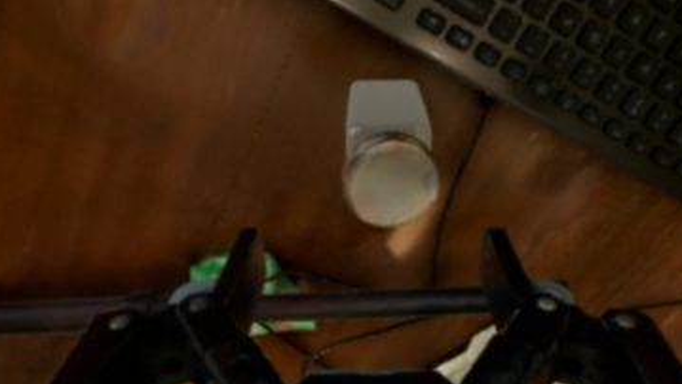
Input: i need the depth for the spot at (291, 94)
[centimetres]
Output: 31.9
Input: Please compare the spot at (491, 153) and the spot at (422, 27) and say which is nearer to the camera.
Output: spot at (422, 27)
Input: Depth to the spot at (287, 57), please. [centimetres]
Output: 30.8
